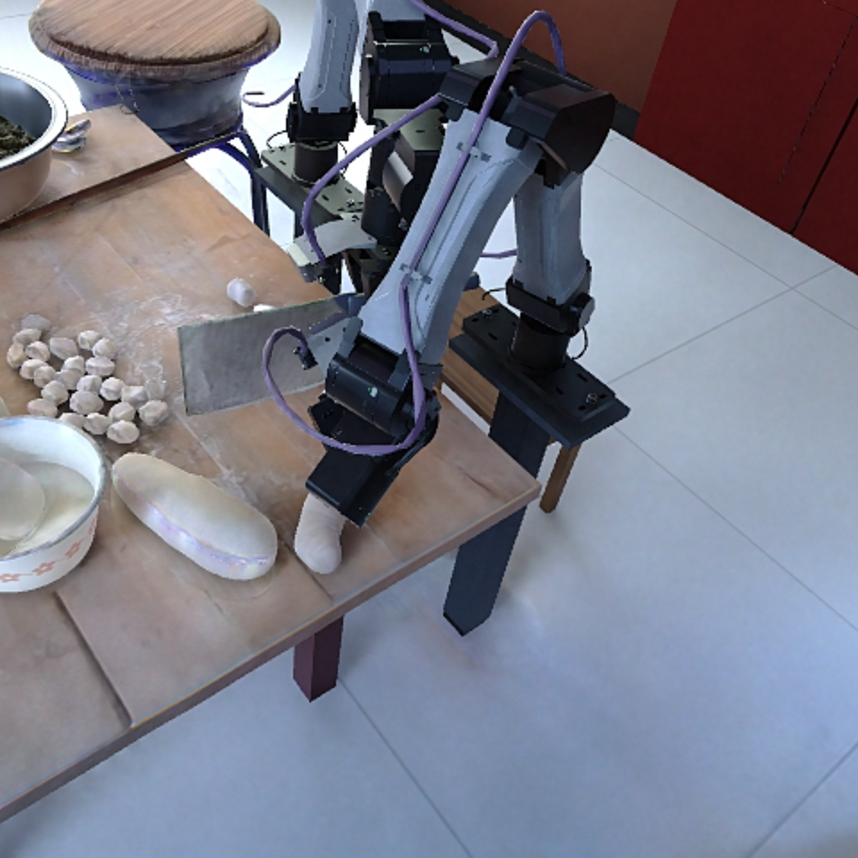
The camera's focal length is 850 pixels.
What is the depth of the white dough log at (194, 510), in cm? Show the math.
Real size: about 7.2 cm
Opposite edges: (171, 546), (213, 484)
Size in pixels = sqrt((213 - 171)^2 + (546 - 484)^2) = 75 px
Depth = focal length * real size / size in pixels = 850 * 7.2 / 75 = 81.6 cm
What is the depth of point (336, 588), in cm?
80.6
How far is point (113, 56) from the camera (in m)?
1.406
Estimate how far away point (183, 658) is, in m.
0.741
